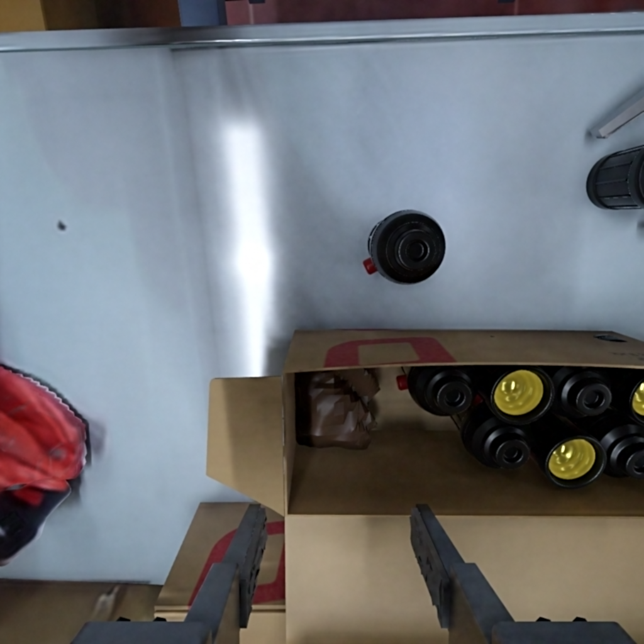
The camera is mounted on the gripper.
### What's the depth to the point at (255, 516) (millimeters)? Just the number.
141

### What is the depth value of the small black flashlight at (404, 255) (millimeters)? Just the number.
189

### Which sits further from the lens, the point at (195, 514) or the point at (446, 498)?
point at (195, 514)

### Between the point at (195, 514) and the small black flashlight at (404, 255), what's the distance (millimeters)? Just the number.
243

### Depth to the point at (83, 427), please. Report lengths in millimeters. Just the number.
282

